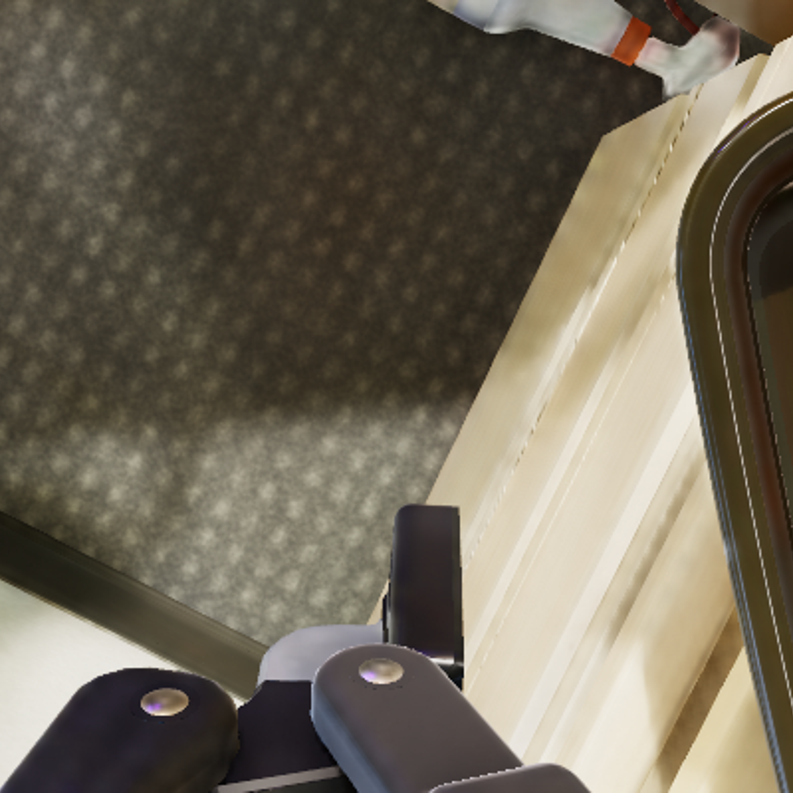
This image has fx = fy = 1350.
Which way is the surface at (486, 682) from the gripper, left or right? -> Left.
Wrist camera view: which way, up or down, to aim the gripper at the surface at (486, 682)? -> Down.
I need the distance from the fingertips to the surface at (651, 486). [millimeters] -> Approx. 251 mm.
